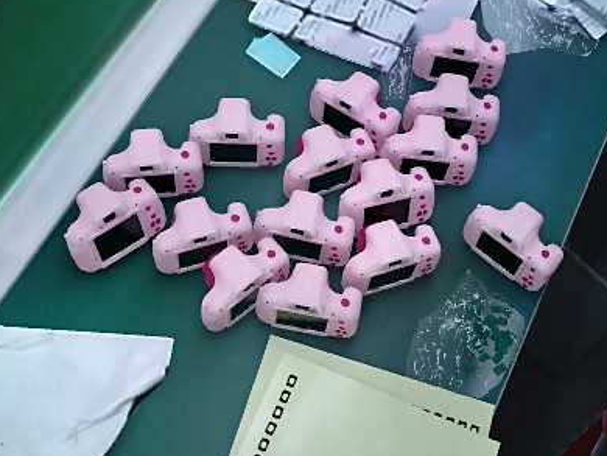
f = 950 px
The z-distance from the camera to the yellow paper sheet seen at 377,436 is 76.4 centimetres.
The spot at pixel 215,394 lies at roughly 77.5 centimetres from the camera.
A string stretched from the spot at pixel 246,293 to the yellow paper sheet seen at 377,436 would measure 15.4 centimetres.
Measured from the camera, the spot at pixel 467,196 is 87.2 centimetres away.
